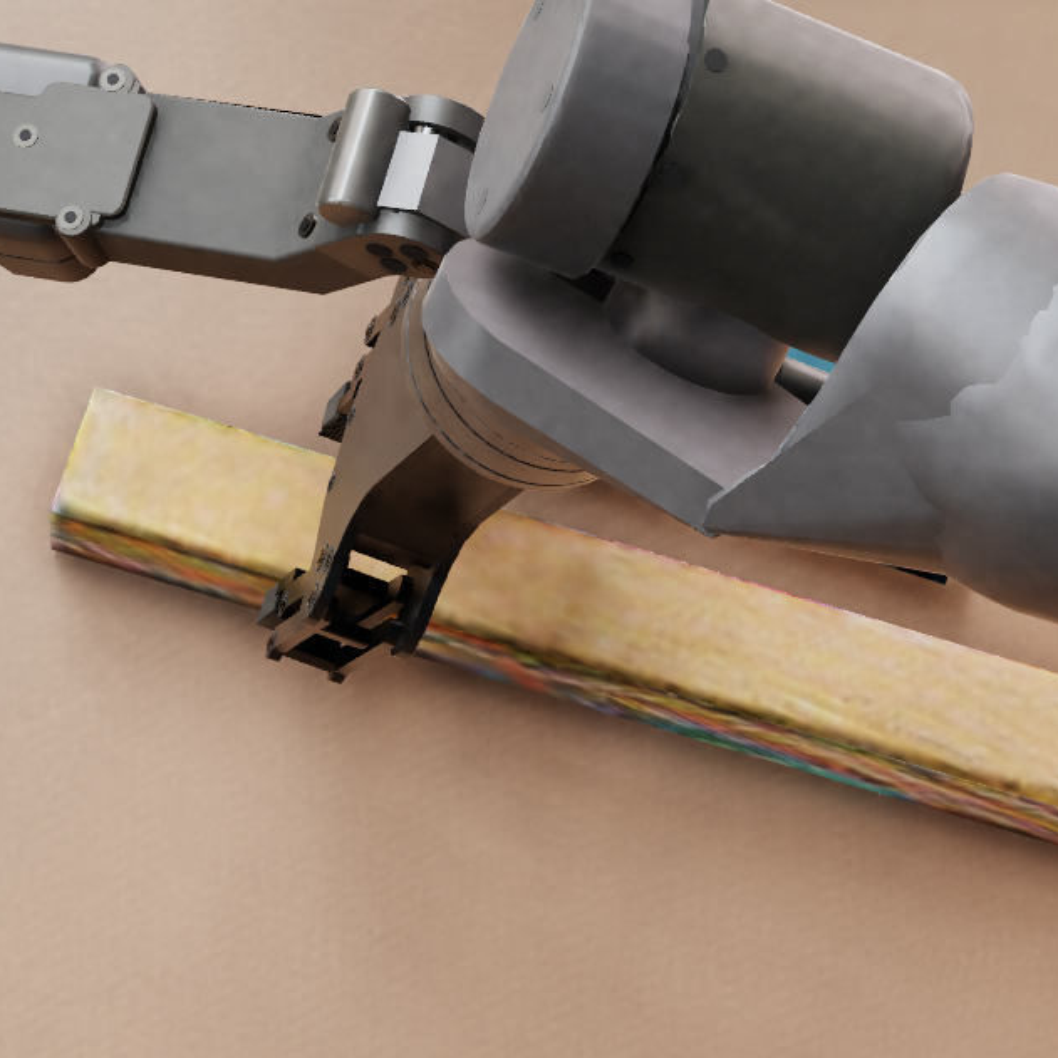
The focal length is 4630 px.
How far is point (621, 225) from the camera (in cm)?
82.0
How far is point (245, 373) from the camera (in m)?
1.11
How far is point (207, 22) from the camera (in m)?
1.14
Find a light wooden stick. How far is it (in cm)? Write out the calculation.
Location: (842, 664)
Endpoints: (777, 762), (824, 603)
Size in pixels = sqrt((824 - 777)**2 + (762 - 603)**2) = 166 px
Physical size ~ 4.1 cm
Depth = focal length * physical size / size in pixels = 4630 * 4.1 / 166 = 114.4 cm
